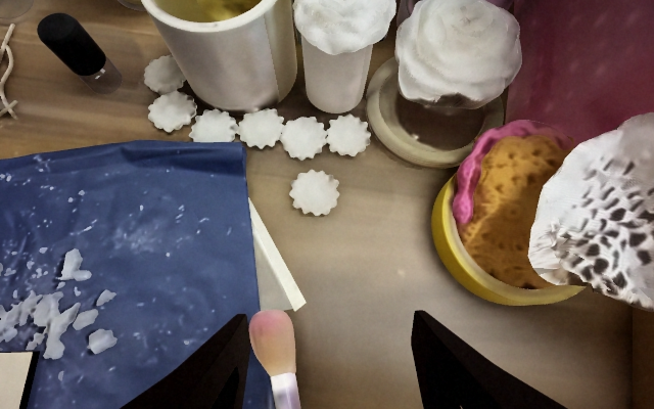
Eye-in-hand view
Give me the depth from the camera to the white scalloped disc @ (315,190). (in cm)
20.6 centimeters.
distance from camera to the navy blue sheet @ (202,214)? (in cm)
20.5 centimeters.
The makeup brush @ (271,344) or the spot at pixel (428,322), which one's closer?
The spot at pixel (428,322).
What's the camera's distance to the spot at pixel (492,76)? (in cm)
17.9 centimeters.
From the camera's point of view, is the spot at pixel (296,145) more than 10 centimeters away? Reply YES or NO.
YES.
